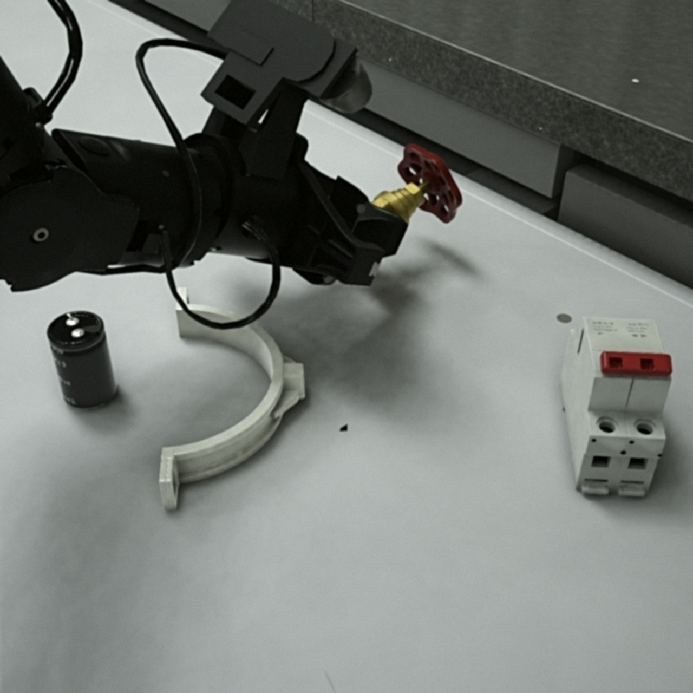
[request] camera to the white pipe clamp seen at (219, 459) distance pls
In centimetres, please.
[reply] 44.9 cm
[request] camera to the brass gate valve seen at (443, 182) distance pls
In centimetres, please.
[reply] 56.1 cm
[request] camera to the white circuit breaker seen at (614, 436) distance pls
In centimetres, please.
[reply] 41.7 cm
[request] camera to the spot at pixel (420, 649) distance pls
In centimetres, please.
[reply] 37.9 cm
